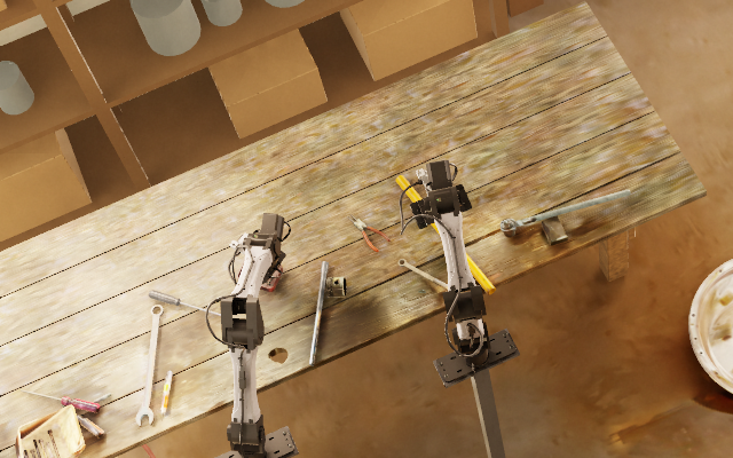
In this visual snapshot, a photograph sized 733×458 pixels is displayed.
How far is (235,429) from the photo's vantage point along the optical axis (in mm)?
3750

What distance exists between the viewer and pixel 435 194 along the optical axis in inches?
138.99

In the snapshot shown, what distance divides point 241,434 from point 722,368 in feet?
5.477

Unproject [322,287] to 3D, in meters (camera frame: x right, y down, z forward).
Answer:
(-0.118, 0.158, 4.058)

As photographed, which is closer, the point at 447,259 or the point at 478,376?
the point at 447,259

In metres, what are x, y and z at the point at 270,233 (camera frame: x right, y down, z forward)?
(-0.244, 0.010, 3.882)

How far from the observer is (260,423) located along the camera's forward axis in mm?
3773

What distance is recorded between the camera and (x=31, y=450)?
12.968 ft

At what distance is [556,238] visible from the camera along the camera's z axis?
401.2cm

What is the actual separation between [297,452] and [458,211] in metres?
0.799

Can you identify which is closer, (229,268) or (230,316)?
(230,316)

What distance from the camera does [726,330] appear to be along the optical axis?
4.719 meters

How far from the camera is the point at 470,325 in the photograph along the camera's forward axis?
11.853 ft

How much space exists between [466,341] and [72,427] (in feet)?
3.445

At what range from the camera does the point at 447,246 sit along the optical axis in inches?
138.09

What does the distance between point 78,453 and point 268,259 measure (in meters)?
0.710
